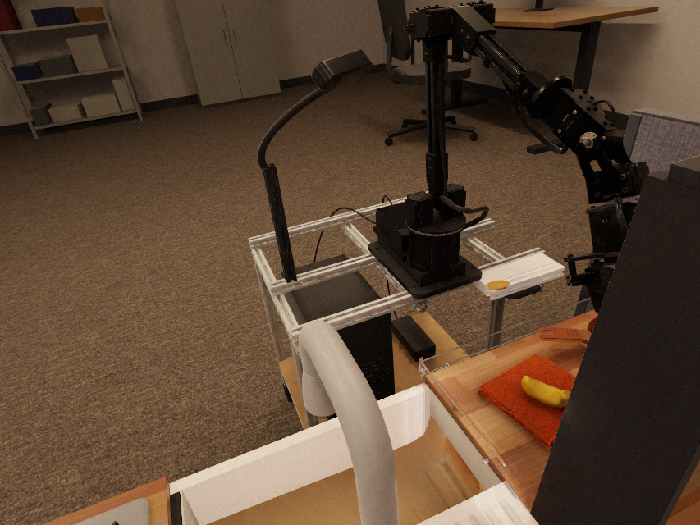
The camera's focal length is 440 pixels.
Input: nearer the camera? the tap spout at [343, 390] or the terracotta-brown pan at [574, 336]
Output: Pretty sure it's the tap spout.
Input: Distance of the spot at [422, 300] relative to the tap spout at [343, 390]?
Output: Straight line: 50.5 centimeters.
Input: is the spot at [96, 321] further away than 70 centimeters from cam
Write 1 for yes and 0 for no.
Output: 1
